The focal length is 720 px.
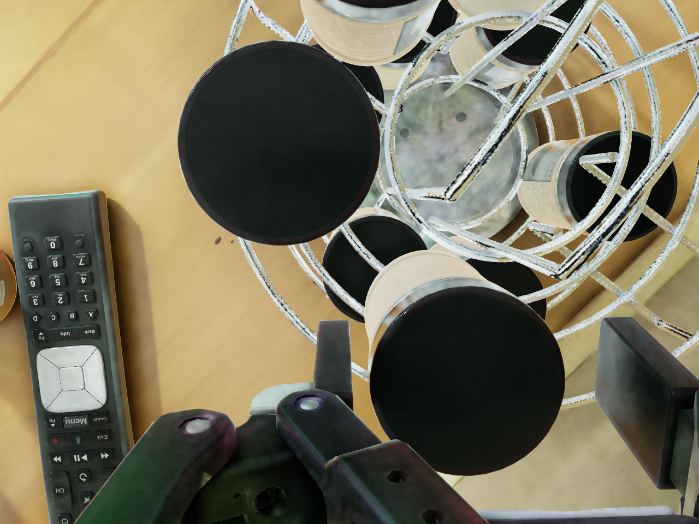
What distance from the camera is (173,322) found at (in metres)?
0.401

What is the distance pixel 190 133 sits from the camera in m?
0.157

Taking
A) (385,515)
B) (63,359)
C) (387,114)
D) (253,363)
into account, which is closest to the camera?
(385,515)

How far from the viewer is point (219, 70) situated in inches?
6.11

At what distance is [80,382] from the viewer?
0.379 m

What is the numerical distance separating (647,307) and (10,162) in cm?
33.9

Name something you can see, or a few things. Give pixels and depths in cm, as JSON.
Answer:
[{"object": "black remote control", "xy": [72, 448], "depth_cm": 38.3}]

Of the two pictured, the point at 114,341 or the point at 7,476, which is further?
the point at 7,476

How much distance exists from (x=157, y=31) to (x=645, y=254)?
28.6cm

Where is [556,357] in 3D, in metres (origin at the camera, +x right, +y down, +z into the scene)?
(0.047, 0.022, 0.163)

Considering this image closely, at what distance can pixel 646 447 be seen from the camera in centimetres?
14.2

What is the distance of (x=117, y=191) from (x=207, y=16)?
0.347ft

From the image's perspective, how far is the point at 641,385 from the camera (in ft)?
0.473

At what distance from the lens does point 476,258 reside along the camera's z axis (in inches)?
8.65

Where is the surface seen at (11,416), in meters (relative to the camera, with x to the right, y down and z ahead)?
(-0.191, 0.088, 0.408)

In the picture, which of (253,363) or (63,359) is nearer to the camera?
(63,359)

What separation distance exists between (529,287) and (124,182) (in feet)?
0.740

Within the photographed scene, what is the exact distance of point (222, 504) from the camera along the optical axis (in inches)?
4.55
